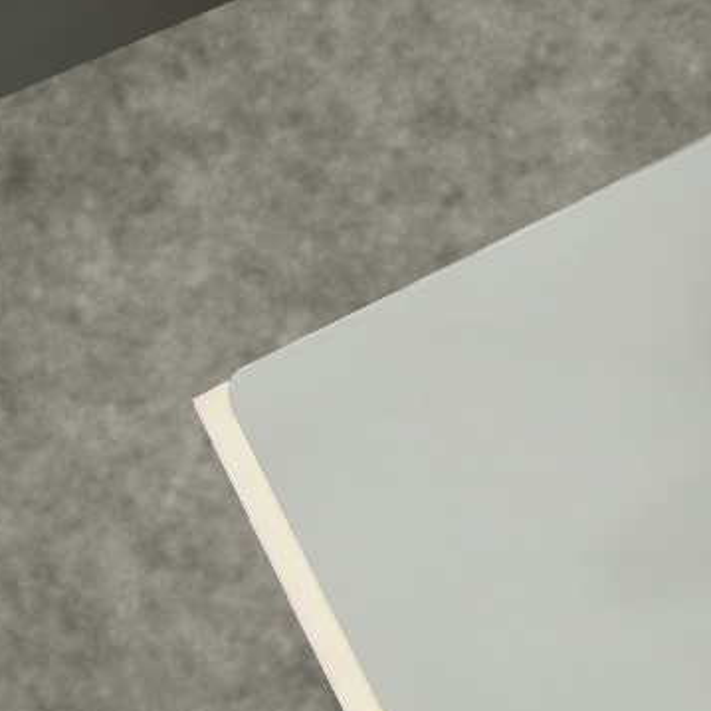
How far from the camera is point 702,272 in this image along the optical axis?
3.547 feet

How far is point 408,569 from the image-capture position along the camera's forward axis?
3.488 ft

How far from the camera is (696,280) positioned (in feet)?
3.54

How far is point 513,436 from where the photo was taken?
3.524ft

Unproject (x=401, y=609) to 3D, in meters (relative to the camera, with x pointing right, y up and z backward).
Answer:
(0.030, -0.166, -1.057)

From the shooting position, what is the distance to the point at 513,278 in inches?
43.40

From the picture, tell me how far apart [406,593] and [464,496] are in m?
0.07

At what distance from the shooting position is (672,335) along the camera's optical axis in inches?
42.26

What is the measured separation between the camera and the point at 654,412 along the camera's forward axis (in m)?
1.06

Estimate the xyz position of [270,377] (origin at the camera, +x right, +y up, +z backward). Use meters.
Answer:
(-0.057, -0.015, -1.113)

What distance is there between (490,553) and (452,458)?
0.226 ft

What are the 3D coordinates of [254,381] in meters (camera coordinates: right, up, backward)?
(-0.068, -0.018, -1.115)

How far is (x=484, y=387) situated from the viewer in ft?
3.56

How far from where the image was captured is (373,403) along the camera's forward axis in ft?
3.60
